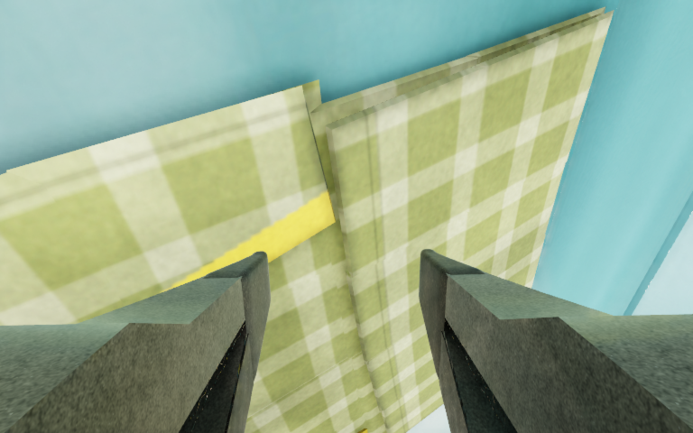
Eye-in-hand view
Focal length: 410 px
Q1. Q: distance between point (215, 120) and point (432, 170)? (Unit: mm)
A1. Around 96 mm

Q2. distance camera point (10, 24)
(Unit: mm)
A2. Around 89 mm

Q3. is point (281, 245) more distant from the lens than point (215, 120)
(Y/N)
A3. Y

Q4. What's nearer the camera in this picture, point (671, 354) or point (432, 170)?
A4. Point (671, 354)

Q5. What is the depth value of point (542, 85)? (Unit: mm)
A5. Around 185 mm

Q6. Give me the range from the camera to point (564, 45). (Unit: mm)
A6. Around 177 mm

Q7. Between point (671, 354) and point (564, 45), how far is it? (Unit: mm)
A7. Around 178 mm

